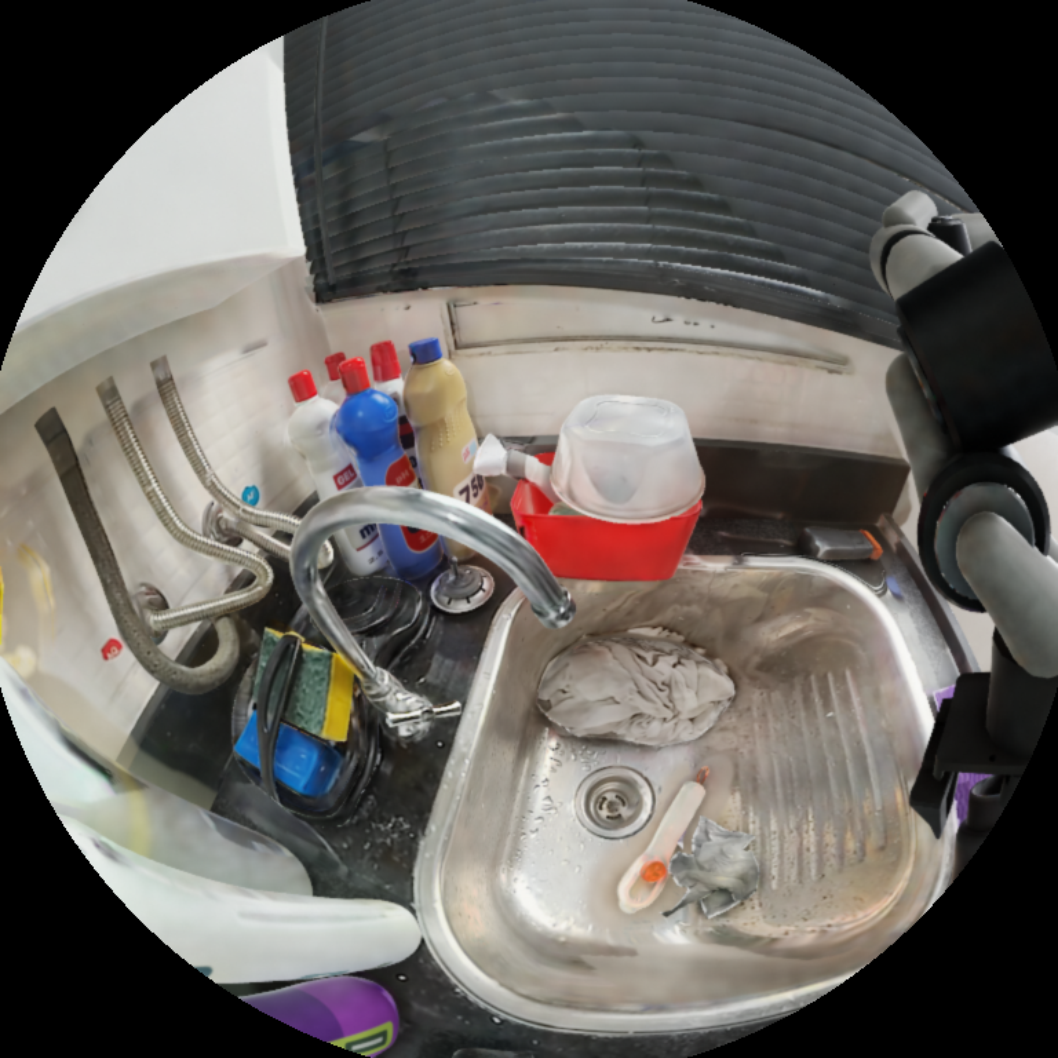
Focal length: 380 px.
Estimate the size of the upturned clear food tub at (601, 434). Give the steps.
Real span ≈ 13.4 cm
Edge pixels: (553, 459), (698, 459)
Apparent span = 698 - 553 = 145 px
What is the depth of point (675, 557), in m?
0.35
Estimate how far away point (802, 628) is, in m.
0.38
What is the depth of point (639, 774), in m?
0.40
